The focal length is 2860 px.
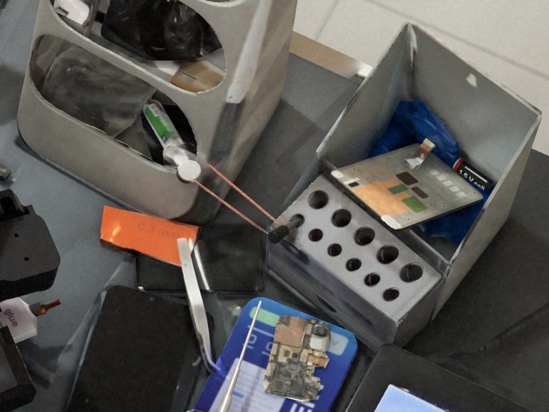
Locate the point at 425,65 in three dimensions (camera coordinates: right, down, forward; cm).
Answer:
(11.4, -10.6, 215.0)

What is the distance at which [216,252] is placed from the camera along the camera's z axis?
2.217 meters

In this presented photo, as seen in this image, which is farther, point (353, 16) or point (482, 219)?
point (353, 16)

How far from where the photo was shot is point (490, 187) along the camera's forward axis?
221.6 cm

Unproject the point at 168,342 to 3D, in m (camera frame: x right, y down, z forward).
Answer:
(-0.081, 0.104, 2.181)

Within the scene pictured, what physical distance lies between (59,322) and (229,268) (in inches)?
5.44

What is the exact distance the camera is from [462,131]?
86.22 inches

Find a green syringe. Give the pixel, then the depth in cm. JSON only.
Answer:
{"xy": [179, 150], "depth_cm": 217.3}

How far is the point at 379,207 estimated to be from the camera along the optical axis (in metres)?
2.114

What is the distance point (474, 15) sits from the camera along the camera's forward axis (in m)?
3.182

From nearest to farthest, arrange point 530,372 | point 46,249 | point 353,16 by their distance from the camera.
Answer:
point 46,249, point 530,372, point 353,16

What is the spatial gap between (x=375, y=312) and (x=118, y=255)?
21.7 centimetres

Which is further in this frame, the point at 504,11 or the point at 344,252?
the point at 504,11

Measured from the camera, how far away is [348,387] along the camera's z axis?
2.178 m

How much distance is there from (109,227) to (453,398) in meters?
0.304

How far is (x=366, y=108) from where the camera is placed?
215.8cm

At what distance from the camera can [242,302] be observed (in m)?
2.204

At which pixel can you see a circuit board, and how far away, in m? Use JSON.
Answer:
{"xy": [305, 341], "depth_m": 2.179}

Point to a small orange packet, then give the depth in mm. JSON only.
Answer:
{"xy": [157, 247], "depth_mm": 2211}

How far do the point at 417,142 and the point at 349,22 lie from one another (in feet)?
3.106
